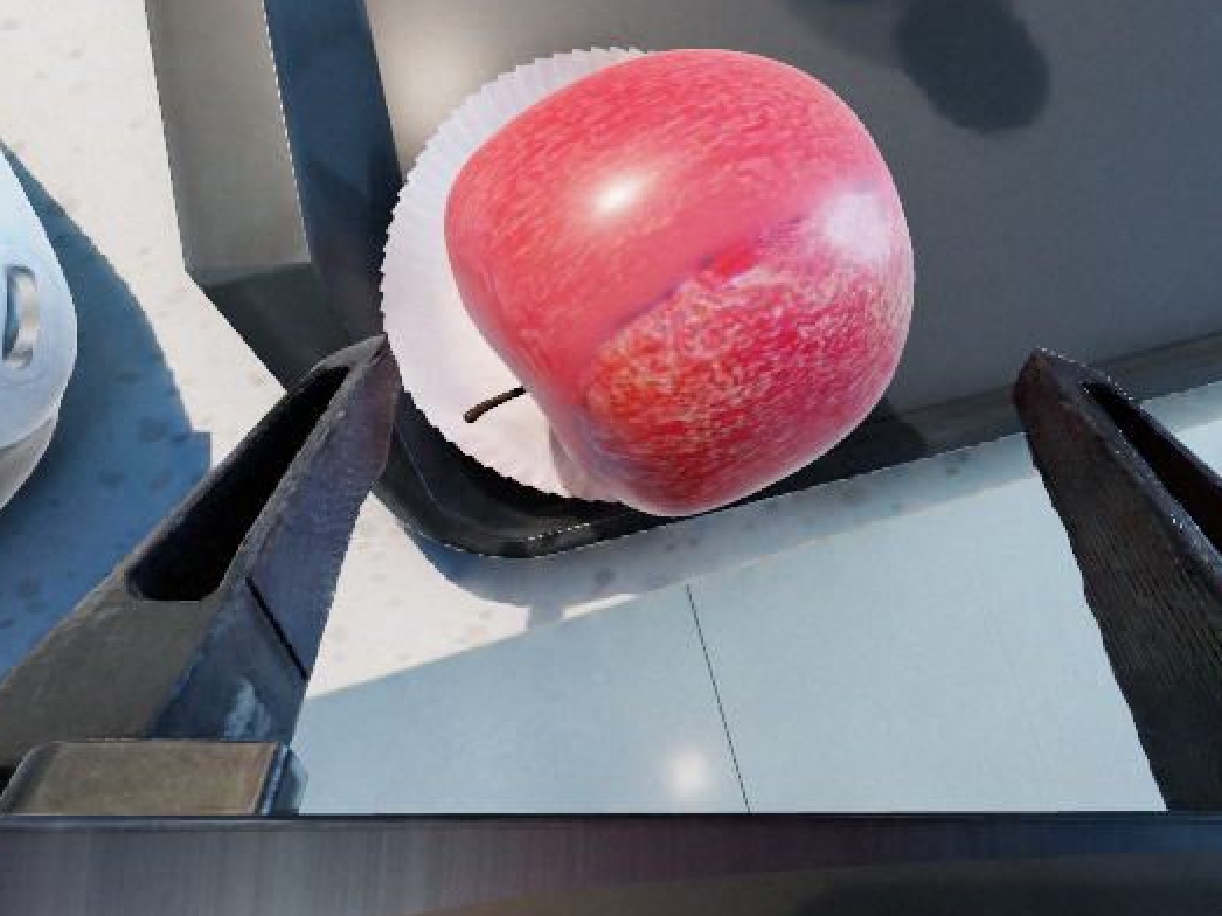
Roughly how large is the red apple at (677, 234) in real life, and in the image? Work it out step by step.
Real span ≈ 7.1 cm
Edge pixels: (658, 53), (706, 511)
Apparent span = √((706 − 658)² + (511 − 53)²) = 461 px
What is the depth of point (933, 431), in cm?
16.8
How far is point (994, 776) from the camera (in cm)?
97.5
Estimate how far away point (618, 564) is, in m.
0.175
